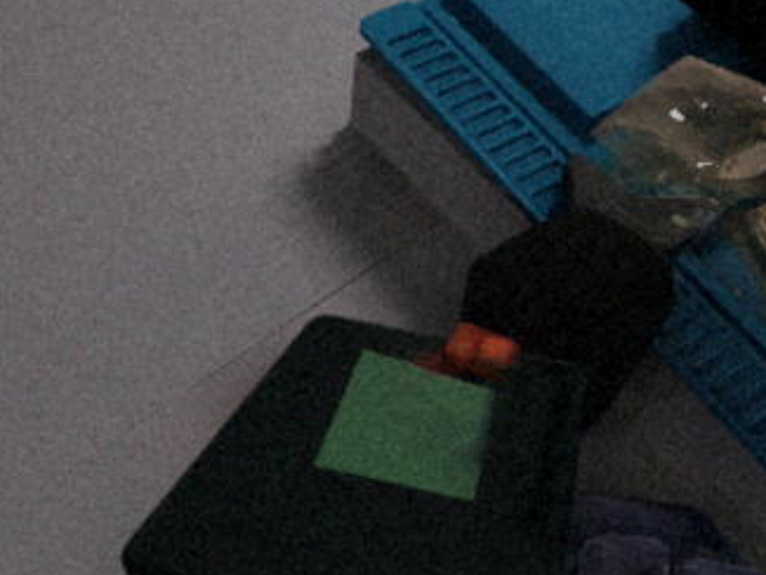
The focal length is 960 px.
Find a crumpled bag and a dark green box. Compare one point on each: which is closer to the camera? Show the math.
Crumpled bag: pixel (748, 142), depth ≈ 26.9 cm
Dark green box: pixel (357, 460), depth ≈ 20.1 cm
Comparison: 20.1 < 26.9
Answer: dark green box
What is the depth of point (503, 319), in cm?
24.3
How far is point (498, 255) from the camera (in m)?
0.246
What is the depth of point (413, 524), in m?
0.194
